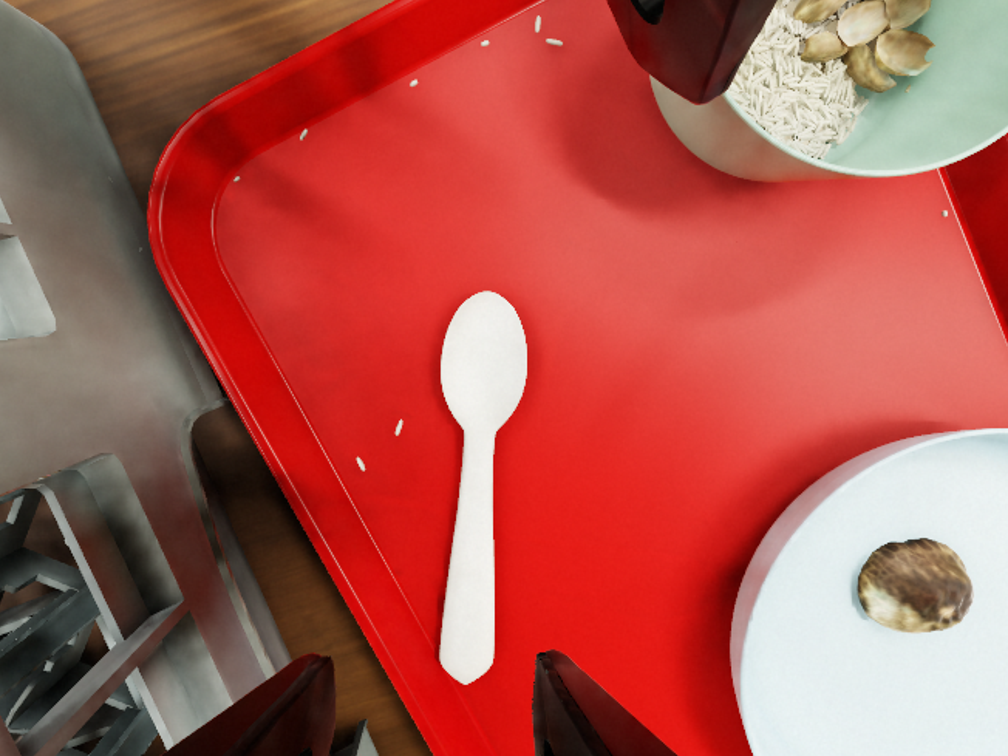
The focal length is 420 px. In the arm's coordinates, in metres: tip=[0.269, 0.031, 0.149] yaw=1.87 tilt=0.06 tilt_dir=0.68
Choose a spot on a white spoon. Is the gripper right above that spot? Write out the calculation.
White spoon: at (498, 379)
Going straight down, the gripper lands at: (442, 472)
Gap right in the image ≈ 0.023 m
Gap up in the image ≈ 0.040 m
Image right, in the arm's axes = (cos(yaw), sin(yaw)) = (cos(1.87), sin(1.87)) = (-0.295, 0.956)
Image up, in the arm's axes = (-sin(yaw), cos(yaw)) = (-0.956, -0.295)
Move = gap right × image right + gap up × image up = 0.023 × (-0.295, 0.956) + 0.040 × (-0.956, -0.295) = (-0.045, 0.010) m
New position = tip + move = (0.269, 0.031) + (-0.045, 0.010) = (0.224, 0.041) m
Length of the move = √((-0.045)² + 0.010²) = 0.046 m
Lined up (within 0.02 m)? 0.046 ≥ 0.02, so no
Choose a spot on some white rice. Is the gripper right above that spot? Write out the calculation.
White rice: at (815, 20)
Going straight down, the gripper lands at: (442, 472)
Gap right in the image ≈ 0.134 m
Gap up in the image ≈ 0.170 m
Image right, in the arm's axes = (cos(yaw), sin(yaw)) = (cos(1.87), sin(1.87)) = (-0.295, 0.956)
Image up, in the arm's axes = (-sin(yaw), cos(yaw)) = (-0.956, -0.295)
Move = gap right × image right + gap up × image up = 0.134 × (-0.295, 0.956) + 0.170 × (-0.956, -0.295) = (-0.202, 0.078) m
New position = tip + move = (0.269, 0.031) + (-0.202, 0.078) = (0.067, 0.109) m
Length of the move = √((-0.202)² + 0.078²) = 0.217 m
Lined up (within 0.02 m)? 0.217 ≥ 0.02, so no
